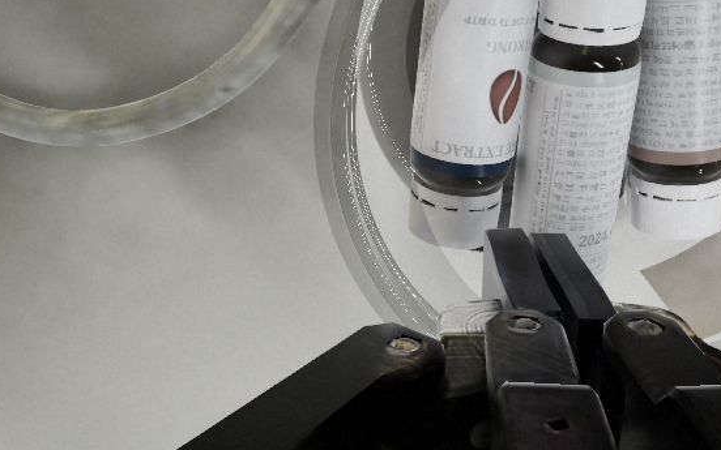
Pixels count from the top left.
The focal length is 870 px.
Estimate the depth separation of pixel [261, 257] relative to pixel [335, 436].
[a] 0.454 m [b] 0.212 m [c] 0.310 m [d] 0.145 m
-> [d] 0.145 m
What's the depth to pixel [265, 252]?
[a] 0.178 m [b] 0.251 m [c] 0.353 m [d] 0.498 m
-> [b] 0.251 m
From the camera's point of view, is pixel [325, 394] or pixel [533, 69] farther away?
[a] pixel [325, 394] [b] pixel [533, 69]
-> [b] pixel [533, 69]
Give me the depth of pixel [103, 34].
[a] 0.054 m [b] 0.026 m [c] 0.225 m [d] 0.110 m
-> [c] 0.225 m
How far is it from pixel [335, 436] over to pixel [251, 363]?
[a] 0.285 m [b] 0.162 m
-> [b] 0.162 m
depth of pixel [251, 363]
[a] 0.136 m [b] 0.264 m [c] 0.514 m [d] 0.999 m
-> [b] 0.264 m
